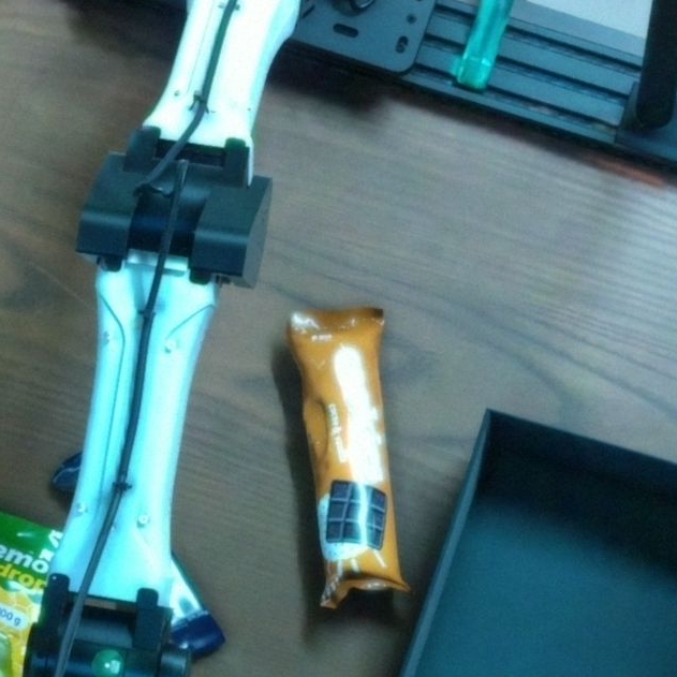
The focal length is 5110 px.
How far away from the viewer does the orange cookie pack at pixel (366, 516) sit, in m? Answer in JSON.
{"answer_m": 3.01}
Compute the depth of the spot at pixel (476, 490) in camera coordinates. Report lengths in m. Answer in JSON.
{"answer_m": 3.05}
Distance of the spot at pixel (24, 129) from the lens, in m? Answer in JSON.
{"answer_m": 3.12}
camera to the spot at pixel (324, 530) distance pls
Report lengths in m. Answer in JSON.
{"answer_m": 3.01}
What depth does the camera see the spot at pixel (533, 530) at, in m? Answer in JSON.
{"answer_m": 3.04}
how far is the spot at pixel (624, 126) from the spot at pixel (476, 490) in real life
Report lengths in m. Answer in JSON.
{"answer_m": 0.24}
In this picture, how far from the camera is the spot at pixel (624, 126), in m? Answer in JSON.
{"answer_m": 3.09}
